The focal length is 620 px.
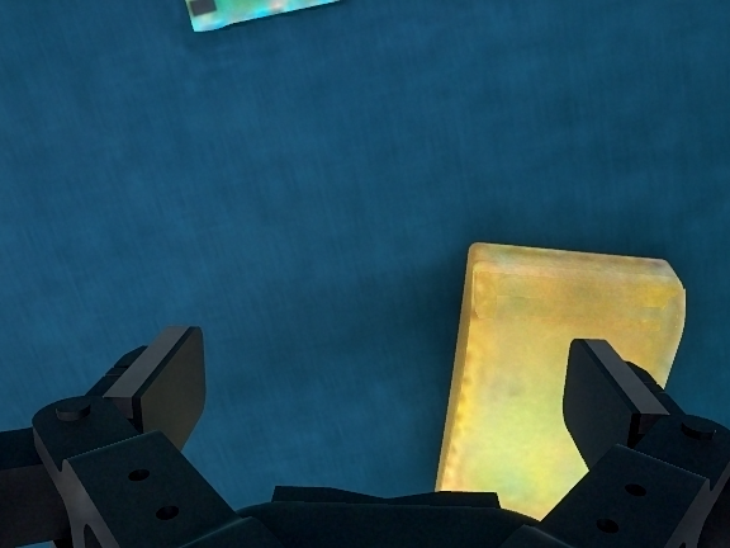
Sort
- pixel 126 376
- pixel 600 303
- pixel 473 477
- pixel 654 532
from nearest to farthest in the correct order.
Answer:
pixel 654 532, pixel 126 376, pixel 600 303, pixel 473 477

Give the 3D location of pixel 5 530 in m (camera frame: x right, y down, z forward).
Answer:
(-0.055, 0.040, 0.098)

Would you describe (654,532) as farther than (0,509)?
No

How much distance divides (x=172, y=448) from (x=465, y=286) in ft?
0.471

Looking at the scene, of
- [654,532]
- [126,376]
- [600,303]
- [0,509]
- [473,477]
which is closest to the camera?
[654,532]

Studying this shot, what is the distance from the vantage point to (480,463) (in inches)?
8.63

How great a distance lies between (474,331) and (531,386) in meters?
0.028

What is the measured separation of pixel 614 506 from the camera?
0.073 meters

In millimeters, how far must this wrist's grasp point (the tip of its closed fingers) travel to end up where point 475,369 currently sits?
61

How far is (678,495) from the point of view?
0.248 ft

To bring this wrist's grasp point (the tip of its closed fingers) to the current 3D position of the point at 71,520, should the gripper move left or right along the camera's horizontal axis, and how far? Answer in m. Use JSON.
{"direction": "left", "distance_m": 0.045}

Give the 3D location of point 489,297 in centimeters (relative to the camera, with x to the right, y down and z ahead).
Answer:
(4.0, 0.8, 19.7)

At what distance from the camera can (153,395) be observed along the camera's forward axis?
116 mm

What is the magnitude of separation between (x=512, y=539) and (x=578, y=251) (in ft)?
0.535

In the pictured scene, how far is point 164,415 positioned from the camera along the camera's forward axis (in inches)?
4.78

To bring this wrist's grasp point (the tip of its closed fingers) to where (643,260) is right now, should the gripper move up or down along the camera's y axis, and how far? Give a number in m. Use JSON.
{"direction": "up", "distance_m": 0.025}

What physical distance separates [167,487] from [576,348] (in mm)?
96

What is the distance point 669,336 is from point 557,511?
145 millimetres

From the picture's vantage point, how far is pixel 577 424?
13.6cm

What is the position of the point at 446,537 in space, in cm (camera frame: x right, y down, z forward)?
(1.0, 3.2, 7.7)

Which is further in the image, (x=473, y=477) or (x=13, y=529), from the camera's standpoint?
(x=473, y=477)

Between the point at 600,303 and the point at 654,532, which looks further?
the point at 600,303

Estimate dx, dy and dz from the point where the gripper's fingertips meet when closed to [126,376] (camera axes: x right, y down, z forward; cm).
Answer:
(-4.9, -0.2, -3.5)

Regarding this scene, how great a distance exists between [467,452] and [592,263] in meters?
0.078

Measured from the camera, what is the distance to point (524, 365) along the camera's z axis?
7.96 inches

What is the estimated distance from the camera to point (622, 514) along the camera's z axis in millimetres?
72

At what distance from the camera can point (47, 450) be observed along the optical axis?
9.2 centimetres
